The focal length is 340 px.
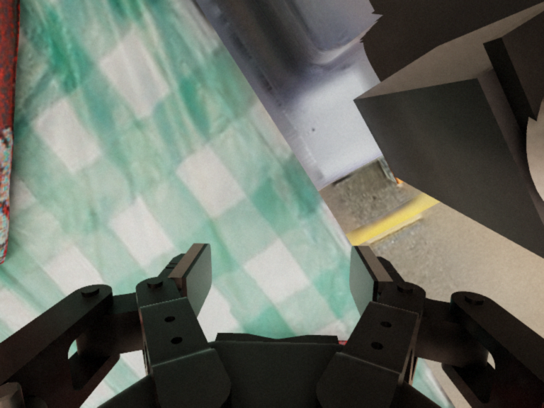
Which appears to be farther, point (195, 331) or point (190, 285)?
point (190, 285)

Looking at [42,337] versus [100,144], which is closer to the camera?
[42,337]

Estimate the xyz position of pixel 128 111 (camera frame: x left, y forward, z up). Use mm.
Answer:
(83, 196, 54)

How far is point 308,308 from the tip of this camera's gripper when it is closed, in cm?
8.9

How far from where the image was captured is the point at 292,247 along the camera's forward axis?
0.217 meters

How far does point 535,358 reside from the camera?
0.076m

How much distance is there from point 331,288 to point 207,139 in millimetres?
124

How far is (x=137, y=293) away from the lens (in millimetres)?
104

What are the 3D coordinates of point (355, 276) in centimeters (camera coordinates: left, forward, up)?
(-3.5, 14.2, -3.1)

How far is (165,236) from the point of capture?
21.8cm

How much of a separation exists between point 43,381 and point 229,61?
162 mm

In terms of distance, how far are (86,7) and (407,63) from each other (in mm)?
674

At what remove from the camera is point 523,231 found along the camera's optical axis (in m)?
0.244

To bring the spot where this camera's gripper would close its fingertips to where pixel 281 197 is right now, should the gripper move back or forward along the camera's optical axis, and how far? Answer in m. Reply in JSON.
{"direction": "forward", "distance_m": 0.058}

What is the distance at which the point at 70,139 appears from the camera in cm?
20.0

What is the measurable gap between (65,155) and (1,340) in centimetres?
15.1

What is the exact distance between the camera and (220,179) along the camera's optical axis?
0.202 meters

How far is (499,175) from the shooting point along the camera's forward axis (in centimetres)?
23.0

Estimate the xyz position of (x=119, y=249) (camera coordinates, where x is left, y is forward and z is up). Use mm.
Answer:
(100, 221, -30)

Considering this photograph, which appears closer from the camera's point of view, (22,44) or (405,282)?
(405,282)

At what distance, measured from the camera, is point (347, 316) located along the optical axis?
0.749 feet

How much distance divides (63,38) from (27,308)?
0.179m

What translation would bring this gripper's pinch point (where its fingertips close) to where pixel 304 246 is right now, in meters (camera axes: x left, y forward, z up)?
(-0.018, 0.064, 0.000)

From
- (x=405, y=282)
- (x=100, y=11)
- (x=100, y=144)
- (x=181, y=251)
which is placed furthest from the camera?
(x=181, y=251)

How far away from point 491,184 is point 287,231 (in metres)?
0.159

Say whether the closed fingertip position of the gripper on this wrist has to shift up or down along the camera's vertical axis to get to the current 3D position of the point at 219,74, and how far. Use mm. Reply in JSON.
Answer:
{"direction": "up", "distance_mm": 100}

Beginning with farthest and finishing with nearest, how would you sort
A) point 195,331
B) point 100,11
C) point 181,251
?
point 181,251, point 100,11, point 195,331
